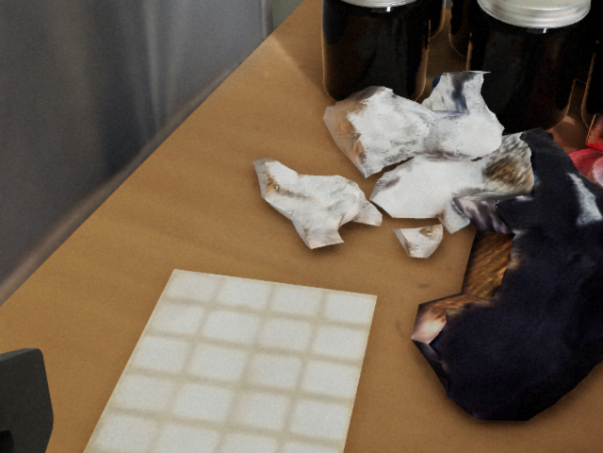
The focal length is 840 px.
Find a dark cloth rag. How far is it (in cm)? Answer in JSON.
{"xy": [587, 260], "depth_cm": 43.3}
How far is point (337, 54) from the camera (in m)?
0.57
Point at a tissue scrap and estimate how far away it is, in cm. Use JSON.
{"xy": [338, 205], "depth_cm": 50.5}
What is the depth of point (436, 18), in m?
0.66
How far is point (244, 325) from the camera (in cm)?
45.5
